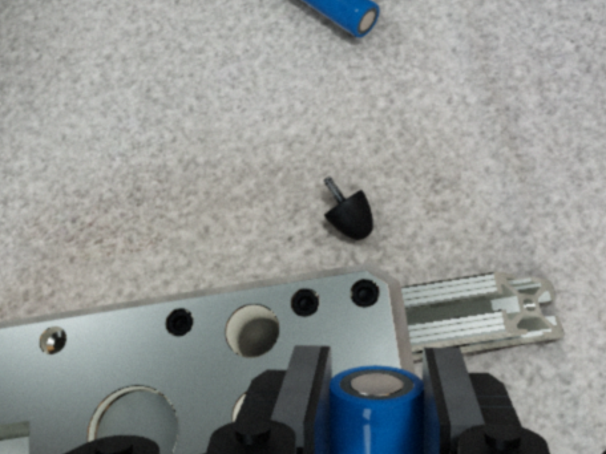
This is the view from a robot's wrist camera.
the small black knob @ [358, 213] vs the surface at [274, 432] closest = surface at [274, 432]
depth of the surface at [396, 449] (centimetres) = 15.1
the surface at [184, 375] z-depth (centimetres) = 29.2
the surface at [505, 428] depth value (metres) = 0.116
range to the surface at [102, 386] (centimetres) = 29.5
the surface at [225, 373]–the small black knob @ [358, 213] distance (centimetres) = 9.9
